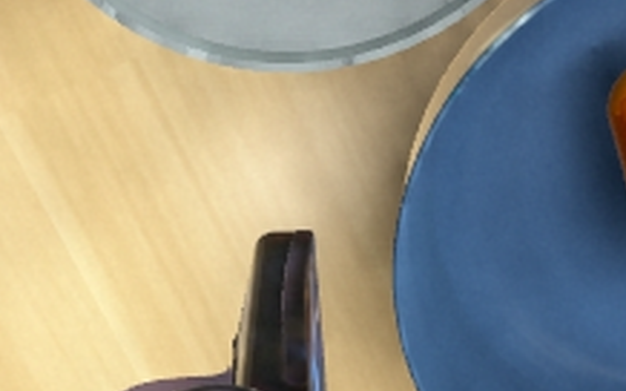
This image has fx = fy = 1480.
1. how far away is the spot at (x=142, y=274) from the camera in this shot
In millimeters, please. Answer in a sentence.
The range from the camera to the spot at (x=142, y=274) is 301 millimetres.
2. Need depth of the spot at (x=124, y=286) from the camera. In millimeters, please. Answer in a sentence.
The estimated depth of the spot at (x=124, y=286) from the camera is 302 millimetres.
3. The spot at (x=437, y=240) — depth? In millimeters, please. Answer in a sentence.
In this image, the depth of the spot at (x=437, y=240) is roughly 286 millimetres.
